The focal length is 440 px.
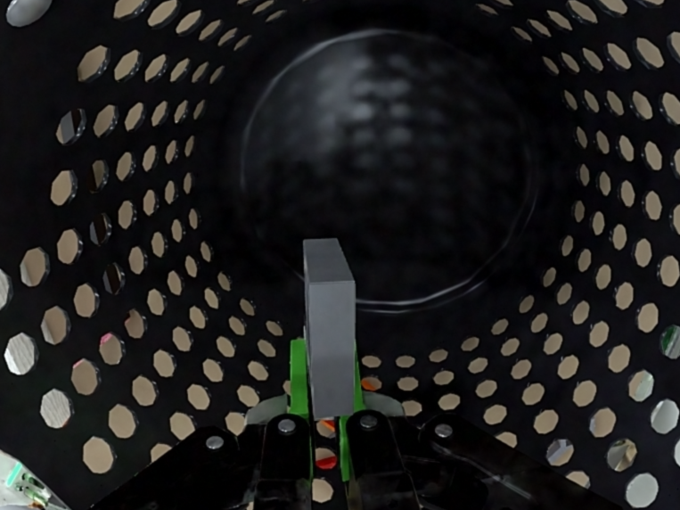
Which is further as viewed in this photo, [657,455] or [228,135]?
[228,135]

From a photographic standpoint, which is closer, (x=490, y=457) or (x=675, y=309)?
(x=490, y=457)

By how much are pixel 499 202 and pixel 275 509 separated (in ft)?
0.724

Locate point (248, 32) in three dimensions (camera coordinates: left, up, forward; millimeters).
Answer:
(41, 100, 178)

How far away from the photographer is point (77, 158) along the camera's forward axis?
127 millimetres

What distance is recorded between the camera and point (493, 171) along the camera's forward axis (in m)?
0.246

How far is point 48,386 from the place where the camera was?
12.1 centimetres

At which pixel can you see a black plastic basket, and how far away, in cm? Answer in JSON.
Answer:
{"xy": [471, 210], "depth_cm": 25.8}

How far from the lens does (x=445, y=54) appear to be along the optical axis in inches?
8.64

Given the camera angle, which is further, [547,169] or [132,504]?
[547,169]

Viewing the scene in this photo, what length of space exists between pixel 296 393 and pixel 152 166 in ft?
0.396

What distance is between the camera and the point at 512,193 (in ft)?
0.822

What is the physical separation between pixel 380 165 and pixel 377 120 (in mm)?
26

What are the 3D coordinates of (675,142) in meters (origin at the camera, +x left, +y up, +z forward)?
(-0.121, 0.038, 0.124)

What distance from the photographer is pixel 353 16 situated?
8.34 inches

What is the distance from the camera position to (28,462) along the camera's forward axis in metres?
0.104

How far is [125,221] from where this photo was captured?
0.286 metres

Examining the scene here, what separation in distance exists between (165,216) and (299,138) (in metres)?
0.092
